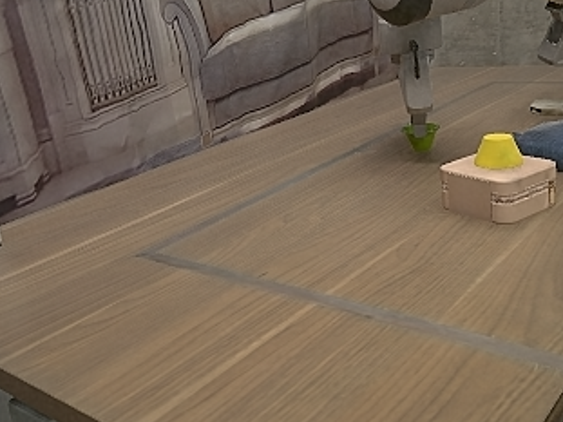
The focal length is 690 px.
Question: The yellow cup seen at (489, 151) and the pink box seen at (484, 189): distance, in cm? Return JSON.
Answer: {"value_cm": 4.8}

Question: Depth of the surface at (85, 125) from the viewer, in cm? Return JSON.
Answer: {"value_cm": 101.1}

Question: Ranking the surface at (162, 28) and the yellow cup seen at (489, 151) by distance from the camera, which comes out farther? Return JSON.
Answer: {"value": "surface at (162, 28)"}

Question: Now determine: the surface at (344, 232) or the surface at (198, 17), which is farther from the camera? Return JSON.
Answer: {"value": "surface at (198, 17)"}

